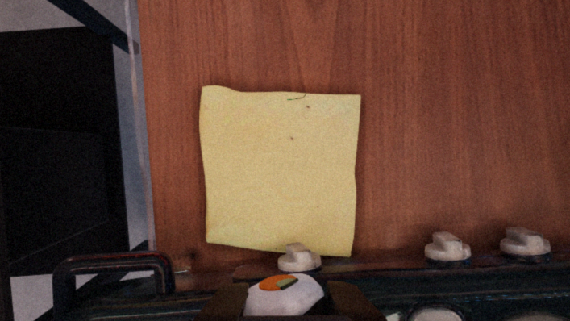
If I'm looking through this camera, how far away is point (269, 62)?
Around 27.4 cm.
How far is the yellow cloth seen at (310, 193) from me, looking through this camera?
The depth is 26.8 cm.
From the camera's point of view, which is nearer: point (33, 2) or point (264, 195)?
Point (264, 195) sits closer.
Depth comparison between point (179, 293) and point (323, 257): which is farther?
Point (323, 257) is further.
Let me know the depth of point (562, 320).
Roughly 23.7 cm.
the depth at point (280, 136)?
I'd estimate 26.7 cm.
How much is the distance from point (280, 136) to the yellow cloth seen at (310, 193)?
About 4.2 cm apart.
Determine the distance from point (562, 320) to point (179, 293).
Estimated: 21.6 cm.
